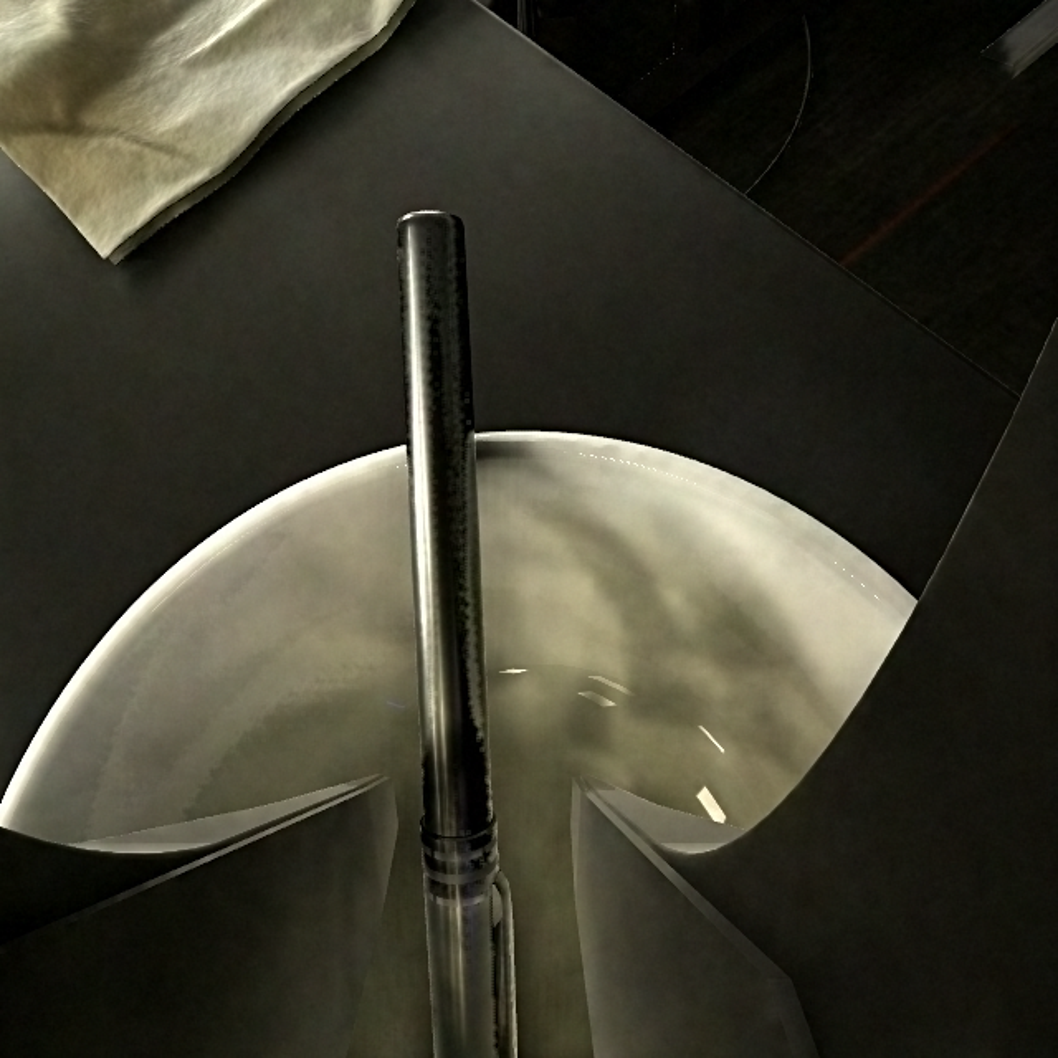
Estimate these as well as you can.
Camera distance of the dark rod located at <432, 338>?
9.4 centimetres.

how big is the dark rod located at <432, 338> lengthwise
My estimate is 8.3 centimetres.

